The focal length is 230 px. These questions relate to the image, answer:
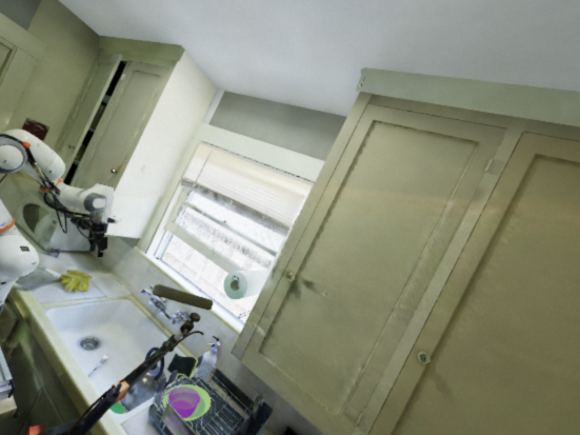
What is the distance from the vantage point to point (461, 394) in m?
0.708

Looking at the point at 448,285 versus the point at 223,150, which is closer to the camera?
the point at 448,285

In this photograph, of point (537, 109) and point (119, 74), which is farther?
point (119, 74)

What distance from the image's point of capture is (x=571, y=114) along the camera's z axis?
753 millimetres

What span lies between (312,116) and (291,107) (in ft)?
0.497

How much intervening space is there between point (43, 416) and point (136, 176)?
46.15 inches

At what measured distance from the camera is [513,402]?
68.1 centimetres

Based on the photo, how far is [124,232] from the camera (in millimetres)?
1395

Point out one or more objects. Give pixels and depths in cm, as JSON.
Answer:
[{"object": "window sash", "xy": [182, 233], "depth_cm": 151.1}, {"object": "dish rack", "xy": [218, 429], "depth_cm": 89.9}, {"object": "cabinet door", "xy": [377, 181], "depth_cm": 87.4}, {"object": "window blinds", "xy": [212, 167], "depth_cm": 147.2}]

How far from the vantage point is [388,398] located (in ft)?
2.420

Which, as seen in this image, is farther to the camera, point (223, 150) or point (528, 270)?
point (223, 150)

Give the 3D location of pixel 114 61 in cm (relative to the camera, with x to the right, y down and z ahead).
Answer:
(-120.0, -104.6, 140.1)

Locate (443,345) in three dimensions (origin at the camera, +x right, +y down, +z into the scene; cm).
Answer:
(41.5, 36.3, 73.8)

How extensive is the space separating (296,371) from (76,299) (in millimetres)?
1259

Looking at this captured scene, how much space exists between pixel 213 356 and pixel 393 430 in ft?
2.588

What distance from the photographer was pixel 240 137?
144.8cm

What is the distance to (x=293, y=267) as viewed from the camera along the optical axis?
887mm

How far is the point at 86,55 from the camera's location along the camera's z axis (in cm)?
152.1
